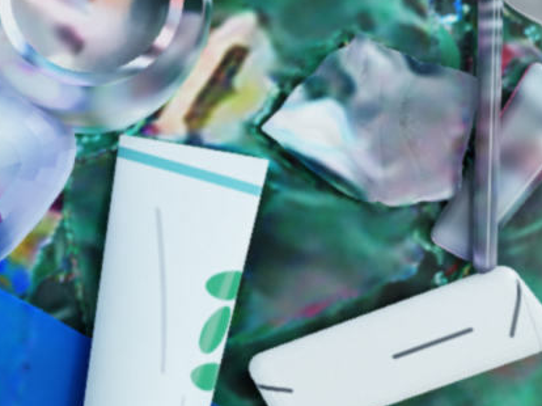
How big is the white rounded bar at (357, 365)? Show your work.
Real size ≈ 7.2 cm
Opposite edges: (264, 398), (526, 306)
Size in pixels = sqrt((526 - 264)^2 + (398 - 306)^2) = 278 px
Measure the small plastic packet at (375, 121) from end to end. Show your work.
Real size ≈ 4.8 cm
Opposite edges: (293, 90), (463, 155)
Size in pixels = sqrt((463 - 293)^2 + (155 - 90)^2) = 182 px
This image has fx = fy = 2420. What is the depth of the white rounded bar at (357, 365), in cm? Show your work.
Distance from the camera = focal length * real size / size in pixels = 2420 * 7.2 / 278 = 62.7 cm
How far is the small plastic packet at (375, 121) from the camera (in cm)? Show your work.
Distance from the camera = focal length * real size / size in pixels = 2420 * 4.8 / 182 = 63.8 cm
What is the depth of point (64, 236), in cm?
63.9
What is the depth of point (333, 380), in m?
0.63
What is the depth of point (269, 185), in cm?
64.2
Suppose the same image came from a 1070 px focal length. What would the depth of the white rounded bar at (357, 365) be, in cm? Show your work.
Distance from the camera = focal length * real size / size in pixels = 1070 * 7.2 / 278 = 27.7 cm
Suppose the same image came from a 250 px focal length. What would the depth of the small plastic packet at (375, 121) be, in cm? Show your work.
Distance from the camera = focal length * real size / size in pixels = 250 * 4.8 / 182 = 6.6 cm
